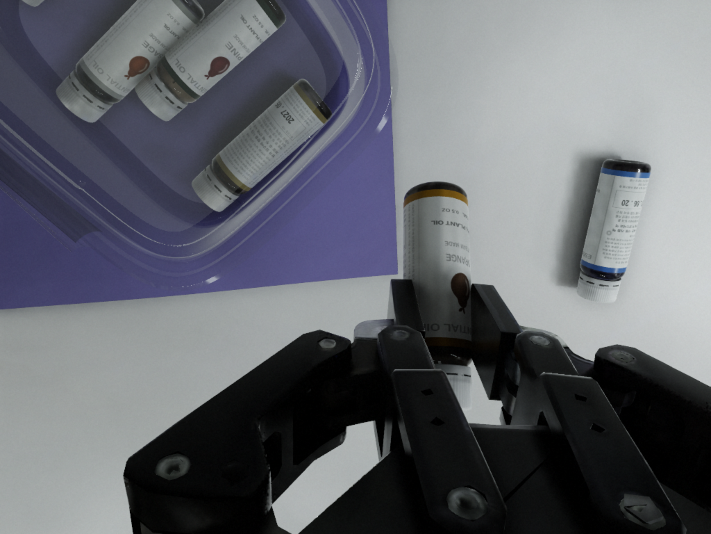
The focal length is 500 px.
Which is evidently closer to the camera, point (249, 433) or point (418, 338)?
point (249, 433)

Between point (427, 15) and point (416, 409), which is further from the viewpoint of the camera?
point (427, 15)

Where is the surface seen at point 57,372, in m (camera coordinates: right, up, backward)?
(-0.185, -0.065, -0.309)

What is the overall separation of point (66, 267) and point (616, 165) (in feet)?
1.01

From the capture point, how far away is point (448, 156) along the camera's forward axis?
0.28 meters

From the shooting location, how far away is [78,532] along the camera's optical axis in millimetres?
348

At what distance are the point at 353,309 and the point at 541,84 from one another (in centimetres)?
16.4

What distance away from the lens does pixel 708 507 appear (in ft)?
0.34

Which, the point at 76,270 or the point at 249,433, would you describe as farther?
the point at 76,270

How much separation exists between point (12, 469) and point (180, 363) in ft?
0.46

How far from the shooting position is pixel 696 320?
1.028 ft

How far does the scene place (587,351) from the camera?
12.50 inches

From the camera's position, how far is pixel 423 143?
274 mm

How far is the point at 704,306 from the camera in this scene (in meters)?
0.31

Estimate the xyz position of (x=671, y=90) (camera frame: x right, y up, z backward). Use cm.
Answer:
(17.1, 9.5, -26.9)

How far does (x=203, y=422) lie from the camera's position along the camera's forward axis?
0.09m

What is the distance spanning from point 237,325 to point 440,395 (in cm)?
22.5
